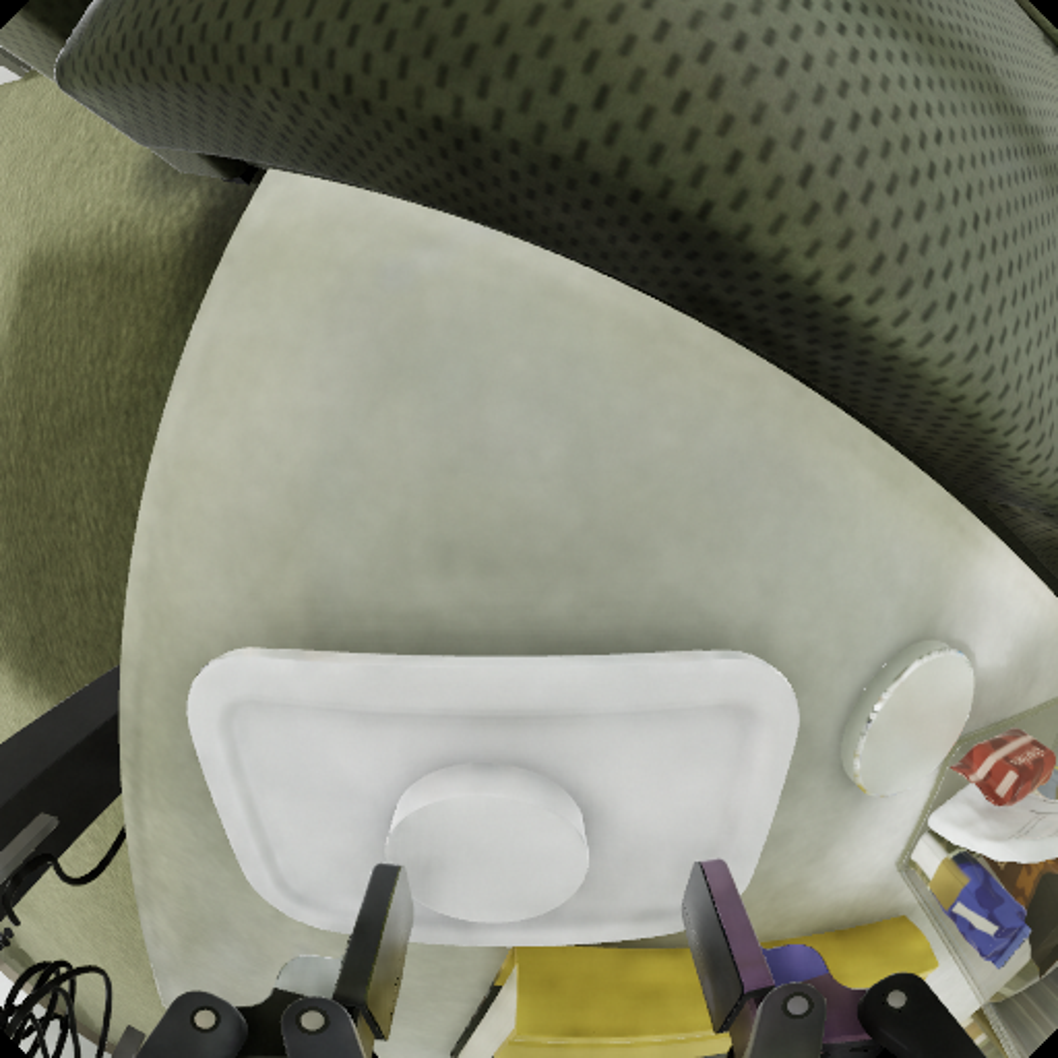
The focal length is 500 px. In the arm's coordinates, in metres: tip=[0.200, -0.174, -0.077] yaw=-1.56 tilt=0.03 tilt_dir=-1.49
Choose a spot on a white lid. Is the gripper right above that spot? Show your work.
White lid: at (362, 775)
Going straight down, the gripper lands at: (549, 863)
Offset right in the picture ~ -0.047 m
Offset up in the picture ~ 0.018 m
Picture right, in the arm's axes = (cos(yaw), sin(yaw)) = (cos(-1.56), sin(-1.56)) = (0.011, -1.000)
Picture up, in the arm's axes = (-sin(yaw), cos(yaw)) = (1.000, 0.011)
Move = offset right * picture right + offset up * picture up = -0.047 * (0.011, -1.000) + 0.018 * (1.000, 0.011) = (0.017, 0.047) m
New position = tip + move = (0.200, -0.174) + (0.017, 0.047) = (0.217, -0.127) m
Length of the move = sqrt(0.017**2 + 0.047**2) = 0.050 m
Lined up (within 0.02 m)? 0.050 >= 0.02, so no
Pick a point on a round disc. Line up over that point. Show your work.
Round disc: at (885, 718)
Going straight down, the gripper lands at: (549, 863)
Offset right in the picture ~ 0.119 m
Offset up in the picture ~ 0.011 m
Picture right, in the arm's axes = (cos(yaw), sin(yaw)) = (cos(-1.56), sin(-1.56)) = (0.011, -1.000)
Picture up, in the arm's axes = (-sin(yaw), cos(yaw)) = (1.000, 0.011)
Move = offset right * picture right + offset up * picture up = 0.119 * (0.011, -1.000) + 0.011 * (1.000, 0.011) = (0.012, -0.119) m
New position = tip + move = (0.200, -0.174) + (0.012, -0.119) = (0.212, -0.293) m
Length of the move = sqrt(0.012**2 + (-0.119)**2) = 0.120 m
Lined up already (within 0.02 m)? 0.120 >= 0.02, so no
